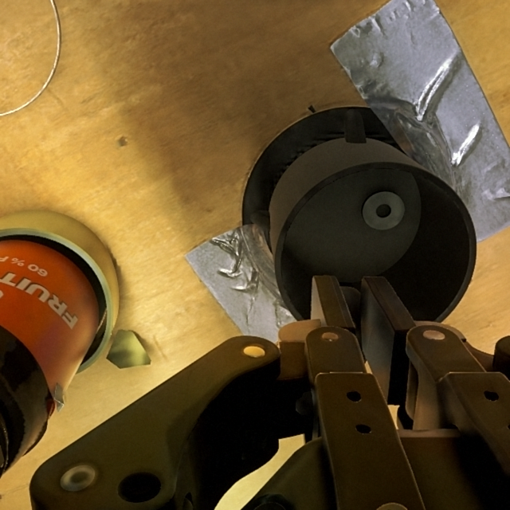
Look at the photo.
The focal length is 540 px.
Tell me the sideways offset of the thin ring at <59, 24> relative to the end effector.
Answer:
11.4 centimeters to the left, roughly.
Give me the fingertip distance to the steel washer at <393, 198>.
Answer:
That's about 11.0 centimeters.
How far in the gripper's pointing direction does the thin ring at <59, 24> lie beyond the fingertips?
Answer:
The thin ring at <59, 24> is 10.8 centimeters ahead.
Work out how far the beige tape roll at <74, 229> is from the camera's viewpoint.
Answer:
It's about 26.5 centimeters away.
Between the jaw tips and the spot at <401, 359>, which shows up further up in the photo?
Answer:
In the photo, the jaw tips appear further up.
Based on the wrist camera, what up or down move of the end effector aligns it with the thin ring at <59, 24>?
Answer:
Roughly 8.8 centimeters up.
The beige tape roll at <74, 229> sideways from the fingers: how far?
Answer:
11.5 centimeters to the left to line up with the beige tape roll at <74, 229>.
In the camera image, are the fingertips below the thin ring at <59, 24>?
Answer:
Yes.
